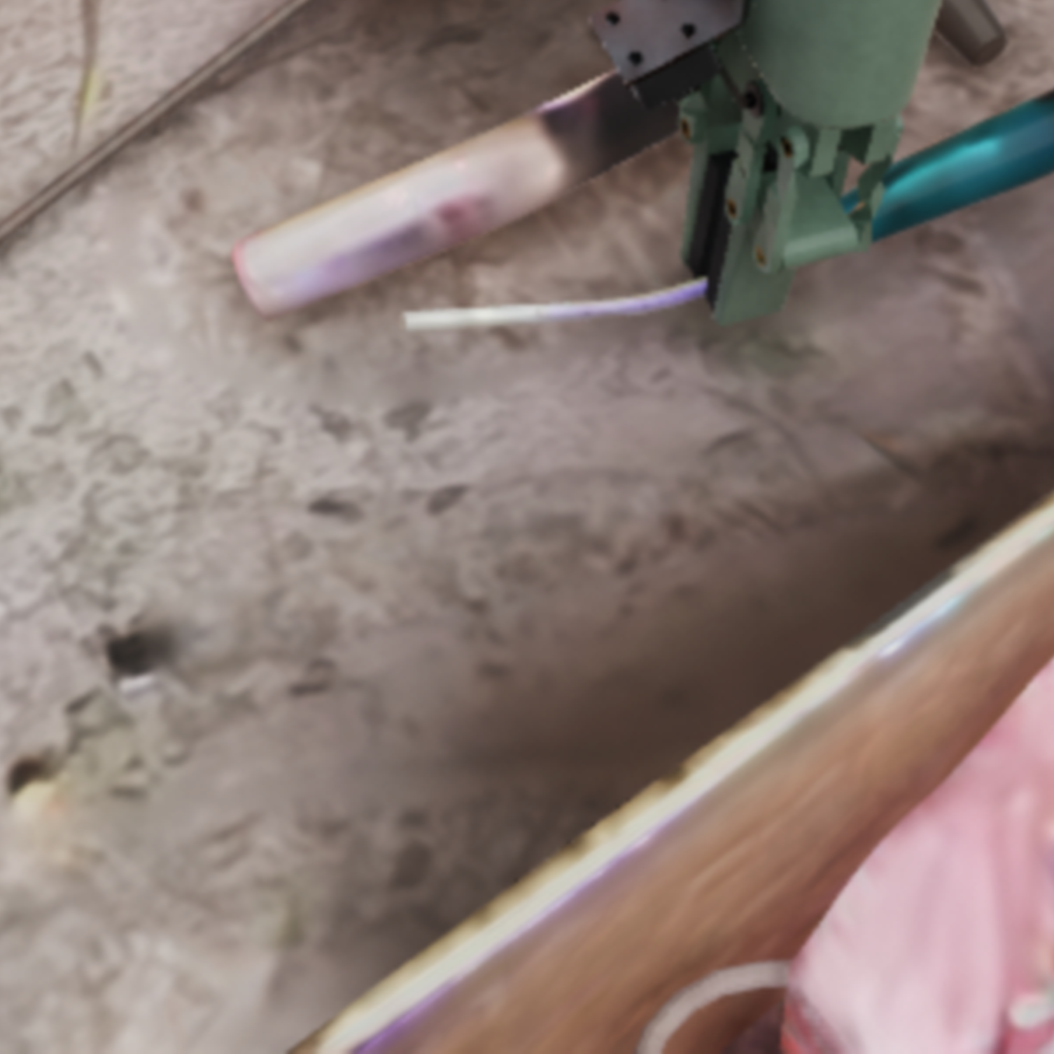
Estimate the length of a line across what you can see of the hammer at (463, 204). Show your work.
Physical span ≈ 2.9 cm
Endpoints: (441, 154), (478, 237)
Apparent span = √((478 - 441)² + (237 - 154)²) = 91 px
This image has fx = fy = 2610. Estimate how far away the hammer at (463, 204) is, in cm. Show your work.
Distance from the camera = focal length · physical span / apparent span = 2610 · 2.9 / 91 = 83.2 cm
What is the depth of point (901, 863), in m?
0.546
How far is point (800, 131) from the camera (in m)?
0.702
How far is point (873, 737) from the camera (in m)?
0.541
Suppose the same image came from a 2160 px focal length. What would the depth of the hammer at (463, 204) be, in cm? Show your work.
Distance from the camera = focal length · physical span / apparent span = 2160 · 2.9 / 91 = 68.8 cm
